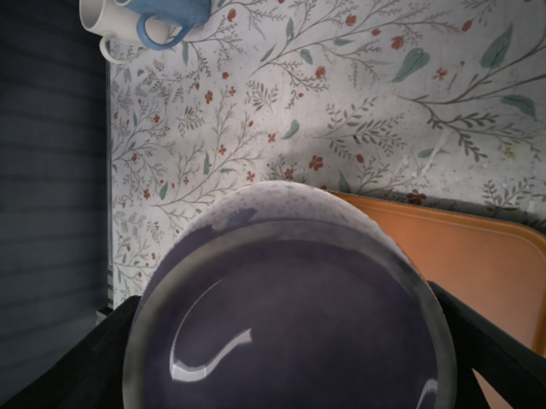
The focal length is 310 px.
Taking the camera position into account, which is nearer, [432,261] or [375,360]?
[375,360]

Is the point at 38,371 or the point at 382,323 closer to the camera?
the point at 382,323

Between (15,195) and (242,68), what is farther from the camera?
(15,195)

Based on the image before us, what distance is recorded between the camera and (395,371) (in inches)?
2.80

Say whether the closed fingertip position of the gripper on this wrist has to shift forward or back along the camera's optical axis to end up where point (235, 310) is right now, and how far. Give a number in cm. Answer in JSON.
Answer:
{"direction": "back", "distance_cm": 3.2}

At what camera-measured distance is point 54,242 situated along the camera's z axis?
61.0 cm

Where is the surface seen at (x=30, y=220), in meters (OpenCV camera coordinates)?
(-0.449, 0.029, 0.578)

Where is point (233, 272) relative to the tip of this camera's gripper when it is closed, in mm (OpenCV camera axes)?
(-12, -17, -33)

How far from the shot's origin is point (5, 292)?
1.806 ft

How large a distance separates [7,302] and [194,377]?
0.675 meters

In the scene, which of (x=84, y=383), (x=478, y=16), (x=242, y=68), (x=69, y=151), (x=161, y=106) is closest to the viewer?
(x=84, y=383)

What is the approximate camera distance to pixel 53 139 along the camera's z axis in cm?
60.4

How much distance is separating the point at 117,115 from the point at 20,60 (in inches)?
7.26

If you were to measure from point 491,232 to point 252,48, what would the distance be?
0.321 metres

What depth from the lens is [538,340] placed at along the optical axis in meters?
0.216

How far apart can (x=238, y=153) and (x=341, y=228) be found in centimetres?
34.7

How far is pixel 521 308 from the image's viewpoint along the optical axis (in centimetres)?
22.3

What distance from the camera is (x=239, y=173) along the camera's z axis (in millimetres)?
400

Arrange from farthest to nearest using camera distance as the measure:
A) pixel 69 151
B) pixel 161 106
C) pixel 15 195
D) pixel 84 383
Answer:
pixel 69 151
pixel 15 195
pixel 161 106
pixel 84 383

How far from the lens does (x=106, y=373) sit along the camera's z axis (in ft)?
0.238

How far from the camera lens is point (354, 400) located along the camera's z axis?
0.071 meters

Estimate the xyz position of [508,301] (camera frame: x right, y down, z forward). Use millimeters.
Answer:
(172, 71, 228)

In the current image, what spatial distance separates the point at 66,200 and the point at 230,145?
424 mm

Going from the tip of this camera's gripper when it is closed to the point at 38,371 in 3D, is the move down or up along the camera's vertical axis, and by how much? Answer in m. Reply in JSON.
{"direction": "down", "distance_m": 0.284}

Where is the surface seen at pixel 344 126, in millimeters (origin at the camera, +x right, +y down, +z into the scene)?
(71, -78, 310)

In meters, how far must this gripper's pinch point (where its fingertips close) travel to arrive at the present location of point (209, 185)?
0.353

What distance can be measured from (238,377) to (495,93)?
270 millimetres
